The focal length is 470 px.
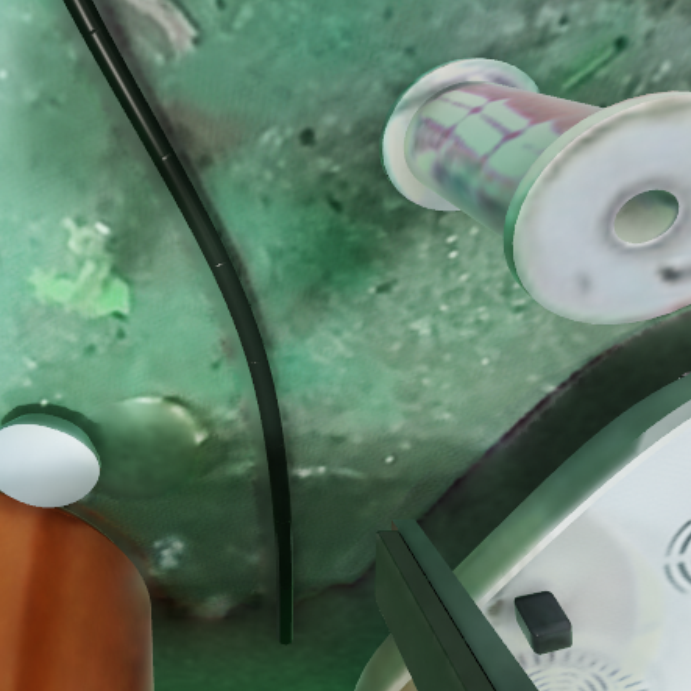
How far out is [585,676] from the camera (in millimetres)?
282

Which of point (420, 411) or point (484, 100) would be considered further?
point (420, 411)

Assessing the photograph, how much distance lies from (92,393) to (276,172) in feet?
0.326

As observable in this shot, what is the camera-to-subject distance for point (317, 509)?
8.60 inches

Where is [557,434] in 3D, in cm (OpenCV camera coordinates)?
(6.3, 2.1, 21.9)

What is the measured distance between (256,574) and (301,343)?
0.115 metres

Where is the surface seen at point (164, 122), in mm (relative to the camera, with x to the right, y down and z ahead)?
(-45, -56, 108)

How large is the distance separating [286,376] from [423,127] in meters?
0.092

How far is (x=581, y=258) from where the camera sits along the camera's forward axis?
0.098 m

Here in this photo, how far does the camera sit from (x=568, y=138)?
3.28 inches

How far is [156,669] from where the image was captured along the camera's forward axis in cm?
26.5

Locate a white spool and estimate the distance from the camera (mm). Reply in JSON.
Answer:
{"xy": [634, 192], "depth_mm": 92}

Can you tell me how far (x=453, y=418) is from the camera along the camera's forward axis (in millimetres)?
204

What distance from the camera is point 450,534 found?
242mm

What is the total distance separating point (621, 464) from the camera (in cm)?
18.5

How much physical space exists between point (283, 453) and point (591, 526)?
0.341 ft
